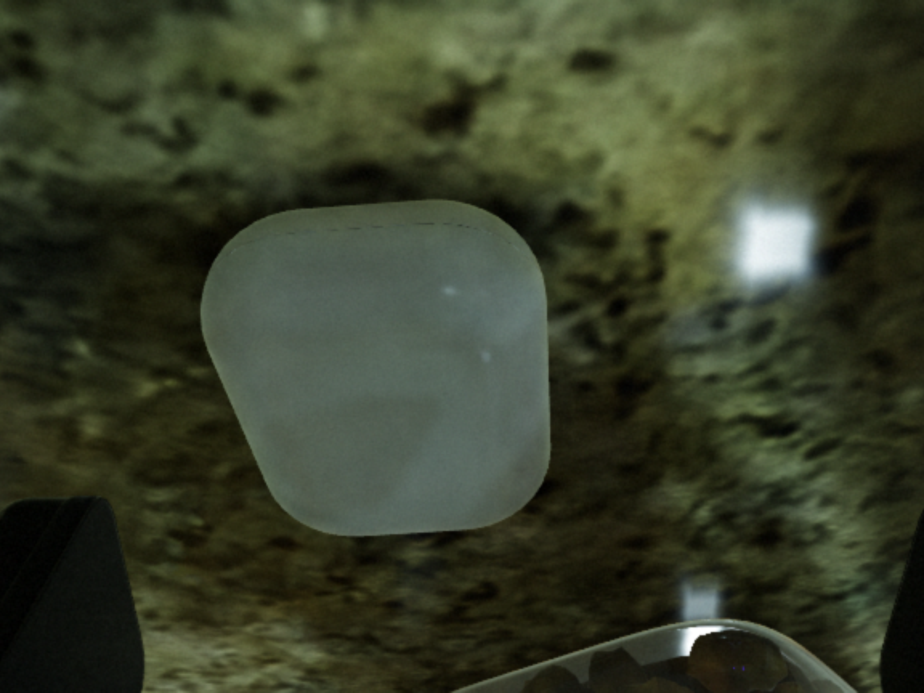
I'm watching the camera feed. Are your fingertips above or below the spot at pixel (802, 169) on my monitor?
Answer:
Below
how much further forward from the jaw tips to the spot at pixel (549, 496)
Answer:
7.8 centimetres
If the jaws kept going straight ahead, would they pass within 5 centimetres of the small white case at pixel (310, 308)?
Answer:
Yep
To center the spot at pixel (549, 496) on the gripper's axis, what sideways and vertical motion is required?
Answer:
Right 1.0 centimetres and down 5.3 centimetres
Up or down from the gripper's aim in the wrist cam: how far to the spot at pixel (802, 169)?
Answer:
Up 1.8 centimetres
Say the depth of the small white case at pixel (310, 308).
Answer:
10.9 centimetres
